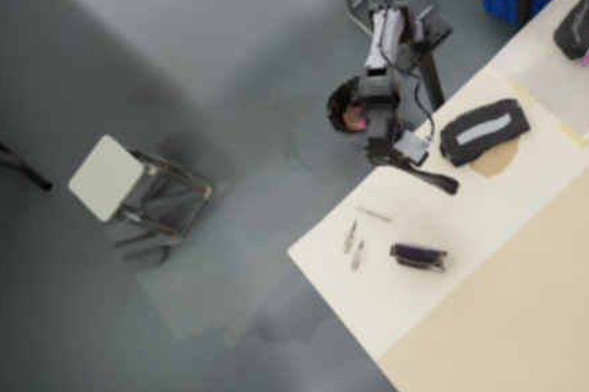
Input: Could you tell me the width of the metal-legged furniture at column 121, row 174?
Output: about 1.8 ft
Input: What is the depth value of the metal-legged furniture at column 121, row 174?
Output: about 6.9 ft
